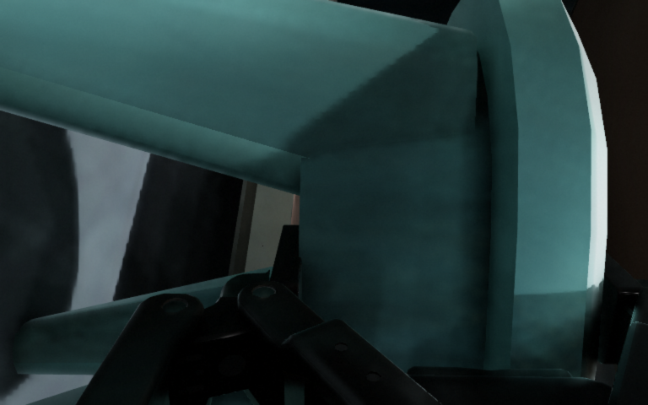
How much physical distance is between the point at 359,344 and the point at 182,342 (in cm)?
3.5

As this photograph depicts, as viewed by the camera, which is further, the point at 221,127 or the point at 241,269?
the point at 241,269

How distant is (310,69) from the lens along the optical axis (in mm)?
134

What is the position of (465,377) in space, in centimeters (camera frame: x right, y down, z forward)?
(2.5, 3.1, 9.4)

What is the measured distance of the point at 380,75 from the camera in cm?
13.5

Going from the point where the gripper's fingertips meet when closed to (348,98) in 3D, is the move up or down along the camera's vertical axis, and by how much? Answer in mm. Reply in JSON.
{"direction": "up", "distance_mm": 40}

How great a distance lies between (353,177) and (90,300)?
332 millimetres

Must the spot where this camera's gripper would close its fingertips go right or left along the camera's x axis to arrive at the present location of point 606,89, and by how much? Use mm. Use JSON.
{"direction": "right", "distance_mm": 468}

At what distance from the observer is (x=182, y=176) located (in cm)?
58.4

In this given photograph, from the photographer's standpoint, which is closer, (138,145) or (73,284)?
(138,145)

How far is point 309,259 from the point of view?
0.448 ft

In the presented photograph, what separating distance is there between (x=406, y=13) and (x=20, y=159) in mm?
1223

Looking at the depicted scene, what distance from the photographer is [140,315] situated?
0.352 ft

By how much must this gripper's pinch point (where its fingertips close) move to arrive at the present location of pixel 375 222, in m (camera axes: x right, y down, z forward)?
(-0.019, -0.008, -0.035)

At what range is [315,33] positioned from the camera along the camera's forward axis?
13.3 centimetres

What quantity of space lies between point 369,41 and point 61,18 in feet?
0.25

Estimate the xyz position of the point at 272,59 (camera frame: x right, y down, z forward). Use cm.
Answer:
(-1.3, -3.6, 13.3)

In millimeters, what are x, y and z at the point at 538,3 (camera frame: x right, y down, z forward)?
(56, -52, 139)

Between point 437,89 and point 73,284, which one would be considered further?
point 73,284

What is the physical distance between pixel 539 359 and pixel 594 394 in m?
0.03

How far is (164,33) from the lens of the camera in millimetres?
130

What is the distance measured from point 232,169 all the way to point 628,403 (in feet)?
0.33

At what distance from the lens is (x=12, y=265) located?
12.31 inches

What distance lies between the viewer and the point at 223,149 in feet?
0.45

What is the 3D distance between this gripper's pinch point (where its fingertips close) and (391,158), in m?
0.04
